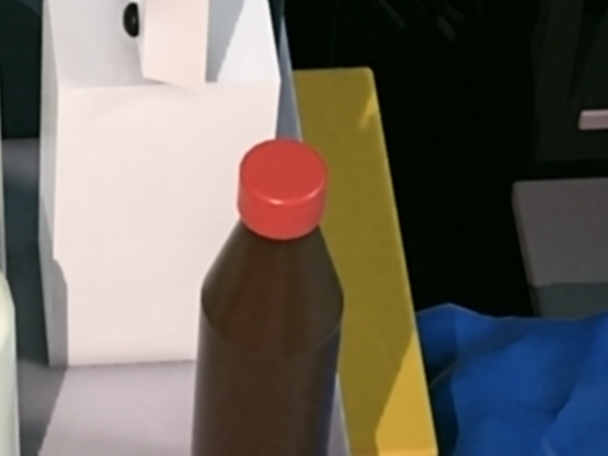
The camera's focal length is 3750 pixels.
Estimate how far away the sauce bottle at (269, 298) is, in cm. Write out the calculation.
True size ~ 5.9 cm
Endpoints: (200, 294), (343, 303)
Size in pixels = sqrt((343 - 200)**2 + (303 - 294)**2) = 143 px
Distance = focal length * true size / size in pixels = 3750 * 5.9 / 143 = 154.7 cm
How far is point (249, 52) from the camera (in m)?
1.611
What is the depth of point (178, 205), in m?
1.656
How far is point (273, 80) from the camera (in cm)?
160.1
